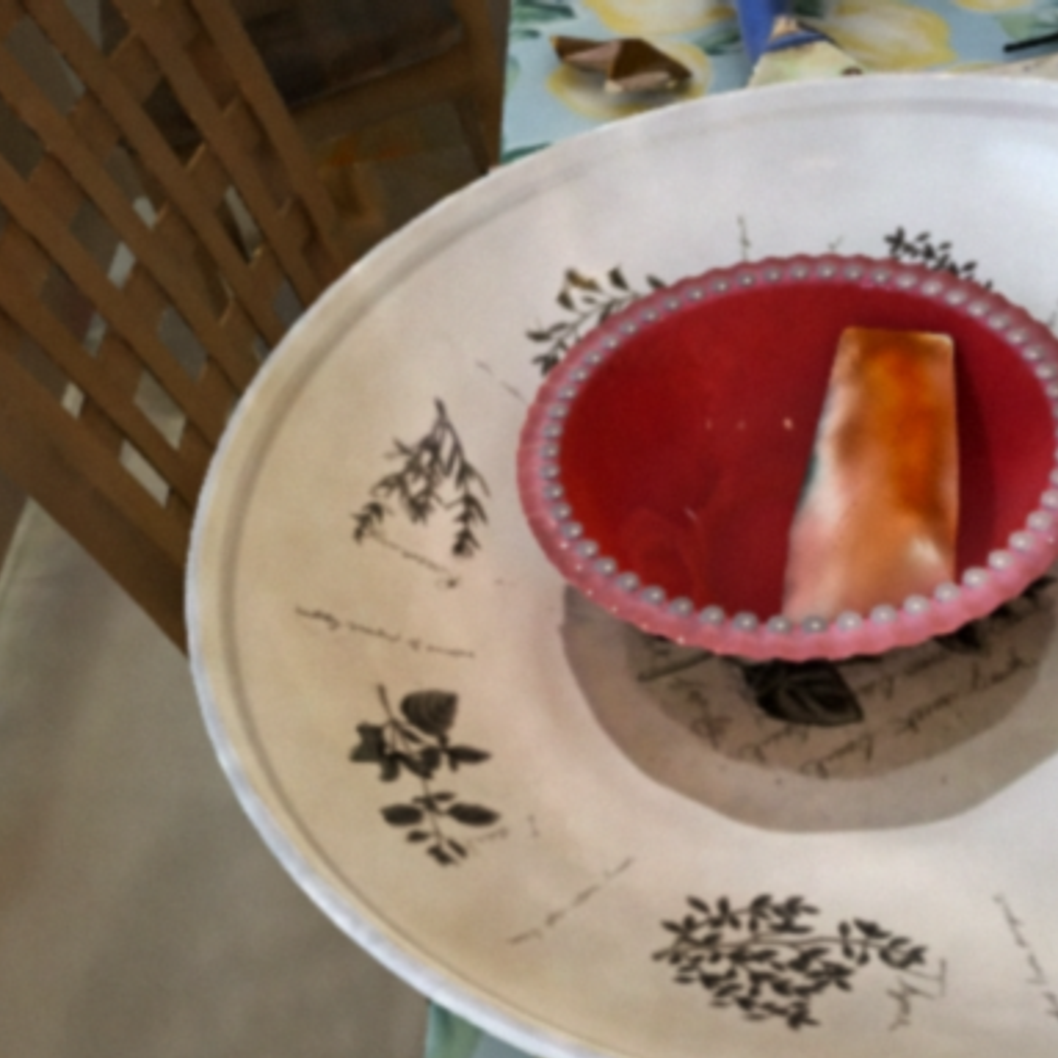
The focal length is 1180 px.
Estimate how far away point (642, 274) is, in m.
0.389
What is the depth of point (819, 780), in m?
0.301
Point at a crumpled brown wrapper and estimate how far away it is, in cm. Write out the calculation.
Pixel: (628, 64)
Edge pixels: (569, 64), (687, 68)
Size in pixels = sqrt((687 - 569)^2 + (68 - 64)^2) = 118 px
Real size ≈ 5.5 cm
Depth = focal length * real size / size in pixels = 1180 * 5.5 / 118 = 55.0 cm
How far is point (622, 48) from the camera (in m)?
0.525
